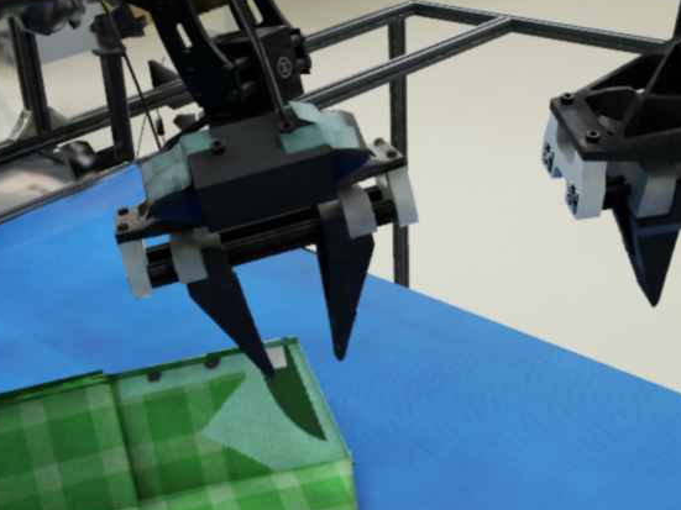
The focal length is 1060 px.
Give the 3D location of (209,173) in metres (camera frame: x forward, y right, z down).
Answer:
(0.425, -0.053, -0.033)

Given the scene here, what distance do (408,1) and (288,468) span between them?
1.111 metres

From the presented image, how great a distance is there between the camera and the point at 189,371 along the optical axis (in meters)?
0.652

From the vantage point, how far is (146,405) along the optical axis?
0.644 meters

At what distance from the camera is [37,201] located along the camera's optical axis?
3.320 feet

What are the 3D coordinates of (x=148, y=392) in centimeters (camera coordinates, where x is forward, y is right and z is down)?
(64.5, -11.8, 8.4)

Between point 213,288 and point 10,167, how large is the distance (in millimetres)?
708

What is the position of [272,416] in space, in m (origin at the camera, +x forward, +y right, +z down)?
(0.657, -0.043, 0.101)

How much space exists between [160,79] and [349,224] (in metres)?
0.847

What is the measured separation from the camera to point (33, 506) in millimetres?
609

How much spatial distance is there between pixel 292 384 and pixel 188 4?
10.58 inches

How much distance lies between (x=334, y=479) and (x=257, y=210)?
0.259 metres

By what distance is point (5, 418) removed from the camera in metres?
0.619

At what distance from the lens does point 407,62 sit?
4.460ft

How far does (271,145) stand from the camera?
0.432 metres

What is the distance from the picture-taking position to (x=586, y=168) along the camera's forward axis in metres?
0.434

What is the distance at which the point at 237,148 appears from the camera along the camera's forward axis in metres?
0.432
